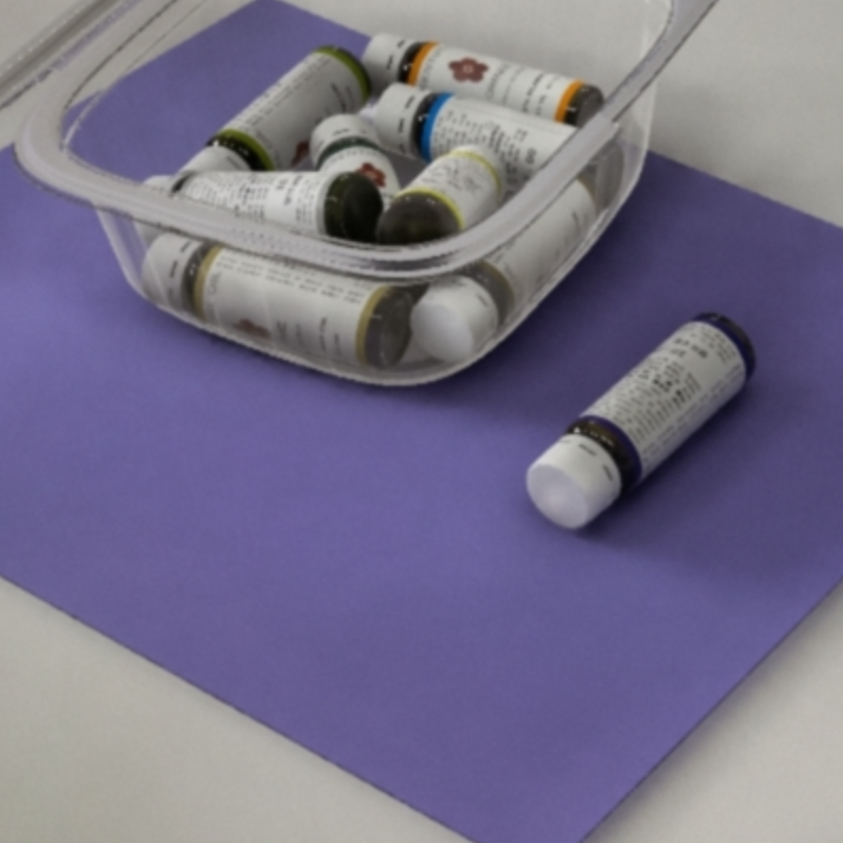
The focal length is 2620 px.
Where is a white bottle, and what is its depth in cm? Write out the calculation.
Position in the image: (700, 382)
Edges: (636, 366), (693, 431)
Apparent span = √((693 - 636)² + (431 - 366)²) = 86 px
Actual span ≈ 2.4 cm
Depth = focal length · actual span / apparent span = 2620 · 2.4 / 86 = 73.1 cm
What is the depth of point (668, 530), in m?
0.70
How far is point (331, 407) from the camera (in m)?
0.74
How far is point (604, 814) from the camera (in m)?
0.62
